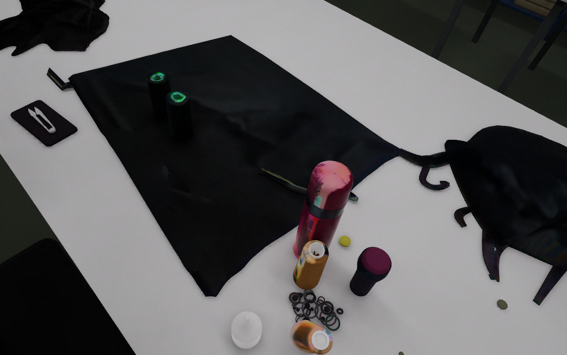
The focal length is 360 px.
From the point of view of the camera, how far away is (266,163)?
2.777ft

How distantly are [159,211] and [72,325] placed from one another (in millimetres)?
575

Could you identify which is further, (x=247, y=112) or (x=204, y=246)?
(x=247, y=112)

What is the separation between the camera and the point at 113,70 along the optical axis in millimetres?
1013

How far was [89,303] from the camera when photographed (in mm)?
1066

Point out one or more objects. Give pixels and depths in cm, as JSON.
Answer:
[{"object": "dark cloth sheet", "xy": [290, 123], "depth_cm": 93.2}, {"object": "smartphone", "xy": [61, 122], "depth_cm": 86.3}, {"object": "long dark strip", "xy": [279, 179], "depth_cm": 81.2}]

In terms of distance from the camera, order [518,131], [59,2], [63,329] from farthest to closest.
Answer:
[59,2]
[63,329]
[518,131]

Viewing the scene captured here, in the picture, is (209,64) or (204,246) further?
(209,64)

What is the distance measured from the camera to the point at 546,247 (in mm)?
733

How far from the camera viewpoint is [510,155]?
2.769 ft

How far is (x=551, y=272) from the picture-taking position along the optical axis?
728 millimetres

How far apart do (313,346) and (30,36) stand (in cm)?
118.1

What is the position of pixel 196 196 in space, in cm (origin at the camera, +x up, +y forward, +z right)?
(-4.0, 76.9, -18.8)

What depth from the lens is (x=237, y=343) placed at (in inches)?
22.62

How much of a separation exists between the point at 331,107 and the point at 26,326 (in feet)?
3.468

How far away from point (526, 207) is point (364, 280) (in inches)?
16.11

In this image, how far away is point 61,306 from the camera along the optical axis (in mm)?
1054

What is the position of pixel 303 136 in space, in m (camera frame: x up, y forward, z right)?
(0.103, 0.905, 0.050)
